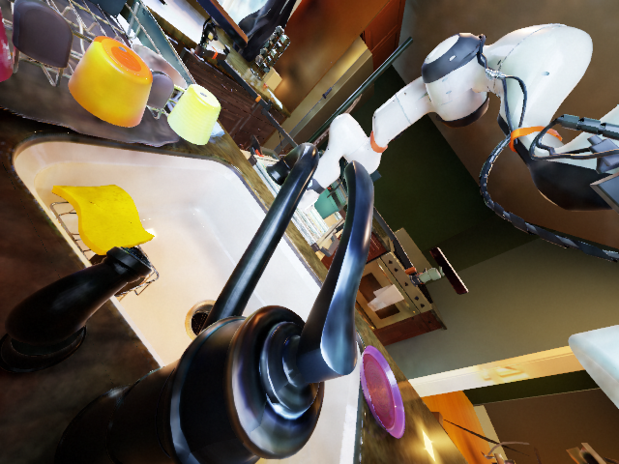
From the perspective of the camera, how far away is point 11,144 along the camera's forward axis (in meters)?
0.224

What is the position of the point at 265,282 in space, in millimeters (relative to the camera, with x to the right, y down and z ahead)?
(-147, 169, 629)

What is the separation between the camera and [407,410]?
0.559 metres

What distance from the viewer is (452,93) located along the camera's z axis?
0.470 metres

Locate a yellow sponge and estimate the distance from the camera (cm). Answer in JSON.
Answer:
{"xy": [99, 207], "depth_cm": 30.0}

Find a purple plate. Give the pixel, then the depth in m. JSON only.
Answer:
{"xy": [375, 377], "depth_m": 0.517}

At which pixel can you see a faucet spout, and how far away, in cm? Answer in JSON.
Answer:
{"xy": [231, 304], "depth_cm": 13.2}

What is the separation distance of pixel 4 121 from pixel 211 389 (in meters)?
0.421

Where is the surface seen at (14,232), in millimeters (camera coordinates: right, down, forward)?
(-296, 0, 190)

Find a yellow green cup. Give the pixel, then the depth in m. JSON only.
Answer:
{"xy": [190, 114], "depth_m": 0.351}

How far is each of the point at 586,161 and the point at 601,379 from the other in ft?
0.947

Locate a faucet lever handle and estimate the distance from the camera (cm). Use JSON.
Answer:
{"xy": [334, 351], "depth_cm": 6.2}

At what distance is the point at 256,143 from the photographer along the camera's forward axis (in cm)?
84.3

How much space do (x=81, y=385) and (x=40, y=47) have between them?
35.4 cm

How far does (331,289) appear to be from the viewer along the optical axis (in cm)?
7.4

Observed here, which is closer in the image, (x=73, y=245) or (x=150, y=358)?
(x=150, y=358)

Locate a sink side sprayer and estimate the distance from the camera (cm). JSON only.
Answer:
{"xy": [49, 312], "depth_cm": 11.1}

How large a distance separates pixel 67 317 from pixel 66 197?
0.297 metres

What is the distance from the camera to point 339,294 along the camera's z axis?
0.073 metres

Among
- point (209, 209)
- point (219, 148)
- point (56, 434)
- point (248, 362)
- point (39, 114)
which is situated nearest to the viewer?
point (248, 362)

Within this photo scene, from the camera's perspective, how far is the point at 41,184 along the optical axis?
28.4 centimetres

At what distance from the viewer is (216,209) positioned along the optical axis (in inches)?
24.44

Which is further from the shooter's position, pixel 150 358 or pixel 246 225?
pixel 246 225
